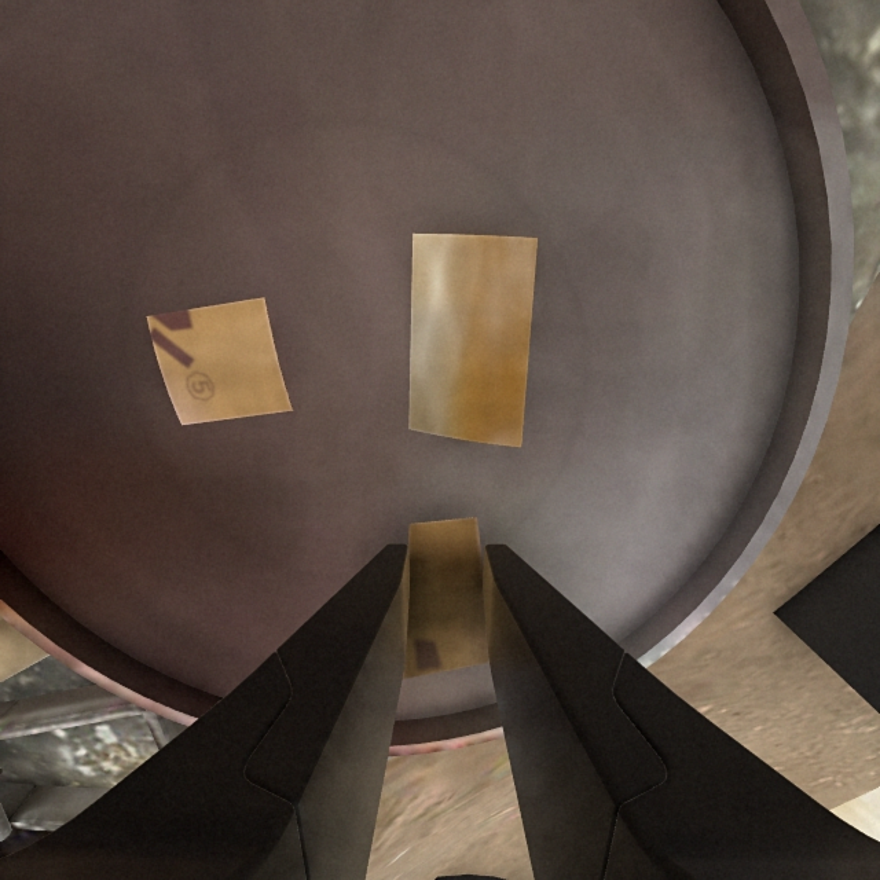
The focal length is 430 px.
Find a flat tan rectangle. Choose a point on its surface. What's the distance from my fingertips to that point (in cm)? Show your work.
Where the fingertips would meet: pixel (440, 567), depth: about 8.5 cm
Flat tan rectangle: pixel (455, 330), depth: about 10.0 cm
Ahead = object depth - fingertip depth = 10.0 - 8.5 = 1.5 cm
Right of the fingertips: about 0.4 cm
Down from the fingertips: about -5.1 cm
Distance = sqrt(ahead^2 + right^2 + down^2) = sqrt(1.5^2 + 0.4^2 + (-5.1)^2) = 5.3 cm
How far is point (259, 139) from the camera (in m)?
0.089
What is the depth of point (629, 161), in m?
0.083
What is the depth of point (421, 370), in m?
0.103
